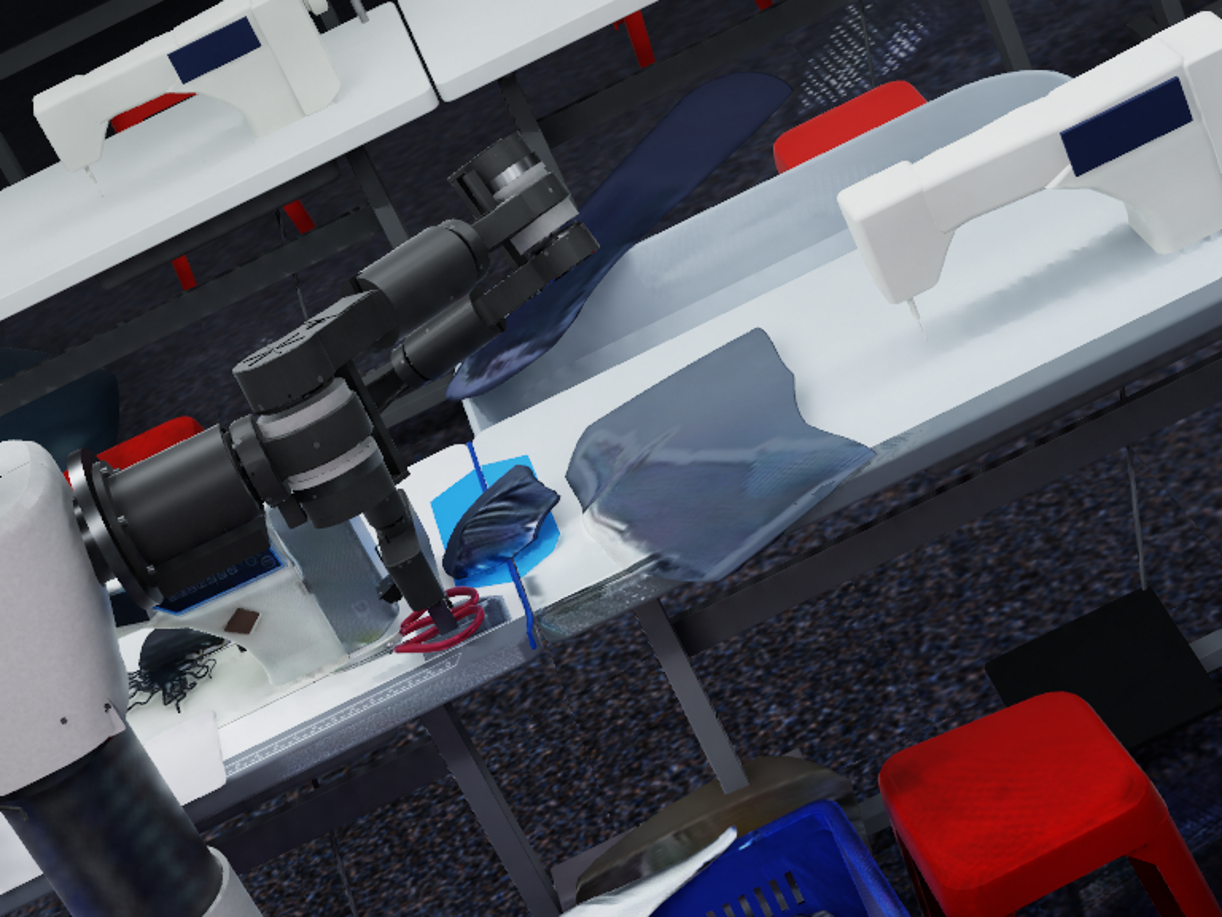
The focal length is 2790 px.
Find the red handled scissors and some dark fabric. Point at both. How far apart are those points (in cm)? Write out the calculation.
Red handled scissors: at (420, 647), depth ≈ 328.2 cm
Dark fabric: at (471, 546), depth ≈ 342.8 cm
Offset in the image plane ≈ 12.5 cm
Depth offset = 342.8 − 328.2 = 14.6 cm
Straight-line distance = √(offset in the image plane² + depth offset²) = √(12.5² + 14.6²) = 19.2 cm
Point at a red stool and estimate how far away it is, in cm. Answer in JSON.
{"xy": [1017, 796], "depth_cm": 317.0}
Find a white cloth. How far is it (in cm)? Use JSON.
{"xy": [624, 903], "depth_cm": 338.3}
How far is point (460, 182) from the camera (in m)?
3.047
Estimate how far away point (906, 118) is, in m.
4.021
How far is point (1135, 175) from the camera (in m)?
3.337
